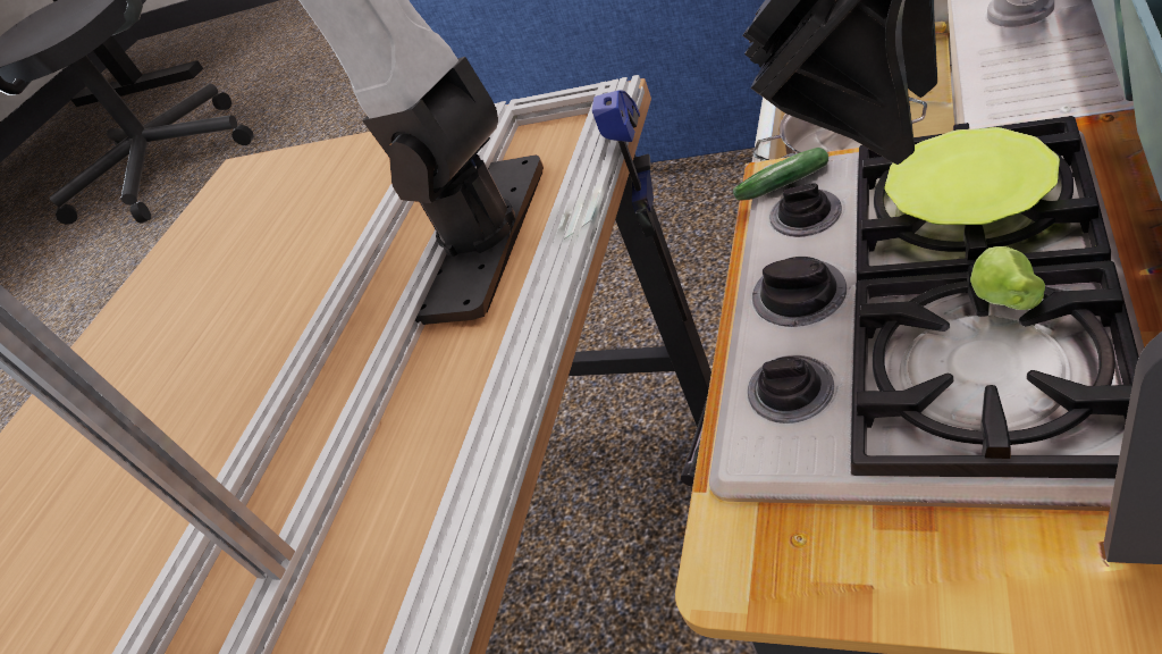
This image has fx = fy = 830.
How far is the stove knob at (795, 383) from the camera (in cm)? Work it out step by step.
Actual span ≈ 3.6 cm
Endpoints: (757, 383), (821, 383)
Apparent span = 821 - 757 = 64 px
Distance from the camera = focal length × actual span / apparent span = 830 × 3.6 / 64 = 46.7 cm
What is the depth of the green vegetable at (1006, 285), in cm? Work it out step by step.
Actual span ≈ 3.0 cm
Endpoints: (1002, 305), (1016, 250)
Apparent span = √((1016 - 1002)² + (305 - 250)²) = 57 px
Distance from the camera = focal length × actual span / apparent span = 830 × 3.0 / 57 = 43.7 cm
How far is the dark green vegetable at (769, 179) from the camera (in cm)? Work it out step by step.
Actual span ≈ 7.4 cm
Endpoints: (733, 195), (828, 153)
Apparent span = √((828 - 733)² + (195 - 153)²) = 104 px
Distance from the camera = focal length × actual span / apparent span = 830 × 7.4 / 104 = 59.1 cm
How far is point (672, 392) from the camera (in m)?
1.234
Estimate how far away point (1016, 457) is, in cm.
39.5
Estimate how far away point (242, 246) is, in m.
0.860
